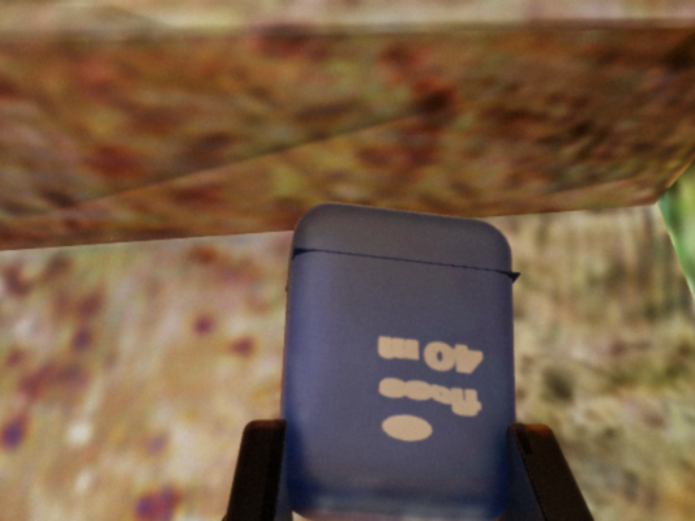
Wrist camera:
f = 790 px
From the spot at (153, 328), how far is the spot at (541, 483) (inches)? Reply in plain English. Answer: Roughly 4.8in in a straight line.
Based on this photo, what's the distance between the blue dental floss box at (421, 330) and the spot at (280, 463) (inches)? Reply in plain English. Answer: The distance is about 1.3in.
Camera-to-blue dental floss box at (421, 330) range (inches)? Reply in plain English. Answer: It's roughly 5.0in from the lens.
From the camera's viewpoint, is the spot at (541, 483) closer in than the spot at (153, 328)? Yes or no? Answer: Yes
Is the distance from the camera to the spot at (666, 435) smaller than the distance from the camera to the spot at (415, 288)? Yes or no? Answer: No
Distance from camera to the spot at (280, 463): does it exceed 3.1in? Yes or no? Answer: Yes
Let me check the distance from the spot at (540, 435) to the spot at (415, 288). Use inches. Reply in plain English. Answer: Estimated: 1.2in.
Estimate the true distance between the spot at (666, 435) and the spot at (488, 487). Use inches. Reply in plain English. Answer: About 4.3in apart.
